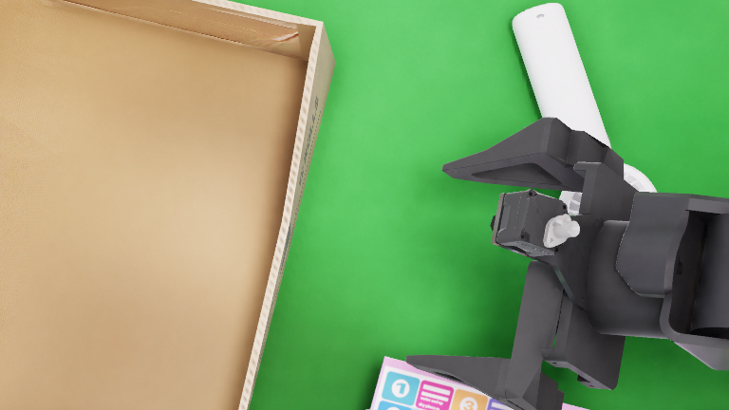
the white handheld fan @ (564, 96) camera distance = 1.6 m
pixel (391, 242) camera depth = 1.6 m
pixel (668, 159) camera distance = 1.6 m
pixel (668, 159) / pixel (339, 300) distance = 0.2 m
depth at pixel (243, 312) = 1.6 m
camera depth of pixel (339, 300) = 1.6 m
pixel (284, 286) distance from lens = 1.6 m
